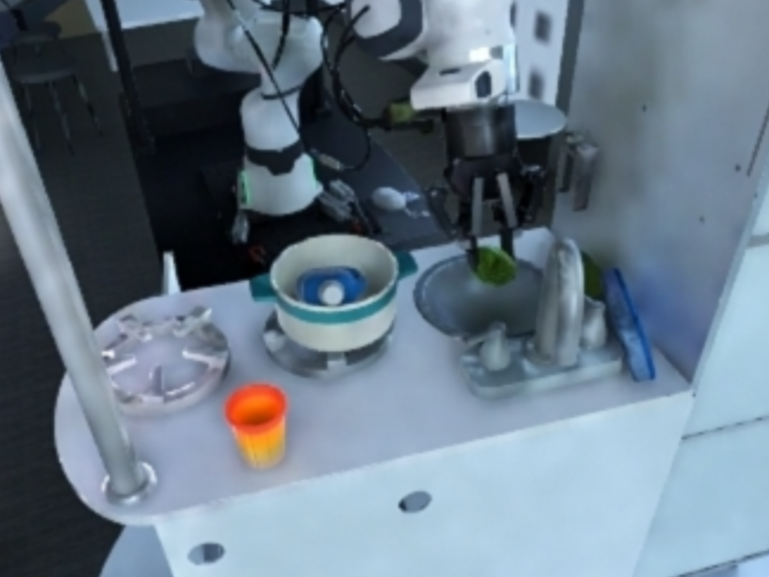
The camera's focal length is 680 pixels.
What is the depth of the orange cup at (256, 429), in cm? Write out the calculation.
Actual size: about 6.9 cm
Edge pixels: (256, 384), (256, 467)
Apparent size = 467 - 384 = 83 px
Depth = focal length * actual size / apparent size = 680 * 6.9 / 83 = 56.5 cm
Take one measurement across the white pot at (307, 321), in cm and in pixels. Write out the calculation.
Actual size: about 13.3 cm
Edge pixels: (289, 334), (379, 244)
Apparent size = sqrt((379 - 289)^2 + (334 - 244)^2) = 127 px
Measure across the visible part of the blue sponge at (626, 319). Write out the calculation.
Actual size: about 11.4 cm
Edge pixels: (610, 271), (646, 379)
Apparent size = sqrt((646 - 610)^2 + (379 - 271)^2) = 114 px
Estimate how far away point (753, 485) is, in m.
0.794
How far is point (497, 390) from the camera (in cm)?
62.4
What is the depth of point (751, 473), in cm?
77.7
